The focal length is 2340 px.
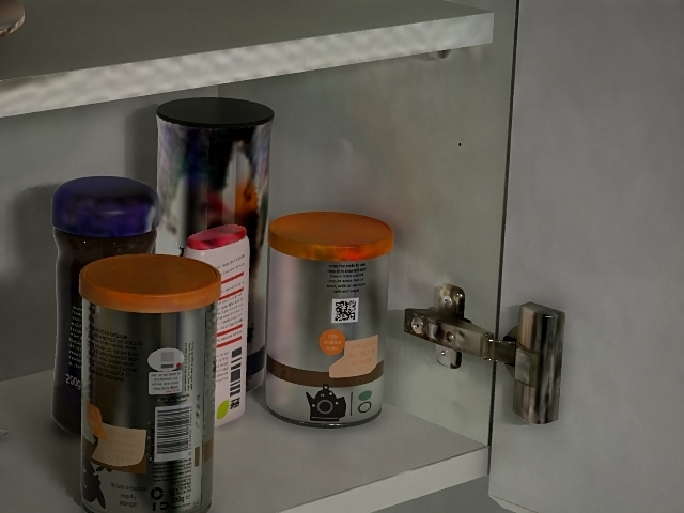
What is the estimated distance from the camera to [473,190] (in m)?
1.367

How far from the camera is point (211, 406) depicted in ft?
4.139

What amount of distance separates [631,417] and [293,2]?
0.991ft

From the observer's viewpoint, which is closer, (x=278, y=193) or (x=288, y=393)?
(x=288, y=393)

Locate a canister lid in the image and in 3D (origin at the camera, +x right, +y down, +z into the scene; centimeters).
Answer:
(192, 276), at (-8.0, 1.1, 125.3)

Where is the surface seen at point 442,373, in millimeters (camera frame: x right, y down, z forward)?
(61, 71, 1412)

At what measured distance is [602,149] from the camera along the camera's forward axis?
1291mm

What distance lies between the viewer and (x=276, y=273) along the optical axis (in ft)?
4.588

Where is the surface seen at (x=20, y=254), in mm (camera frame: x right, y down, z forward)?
(-199, -1, 1451)

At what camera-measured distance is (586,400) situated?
4.370 ft

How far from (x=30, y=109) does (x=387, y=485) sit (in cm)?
34.2

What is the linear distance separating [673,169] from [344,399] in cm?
26.3

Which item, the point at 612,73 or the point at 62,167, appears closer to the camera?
the point at 612,73

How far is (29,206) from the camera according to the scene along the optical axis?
144.6 centimetres

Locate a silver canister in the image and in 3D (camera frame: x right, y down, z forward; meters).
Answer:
(169, 379), at (-0.091, 0.065, 1.233)

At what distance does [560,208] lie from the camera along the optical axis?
4.327 ft

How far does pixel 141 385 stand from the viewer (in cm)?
123.1

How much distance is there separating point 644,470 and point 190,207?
0.319 m

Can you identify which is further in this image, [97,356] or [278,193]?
[278,193]
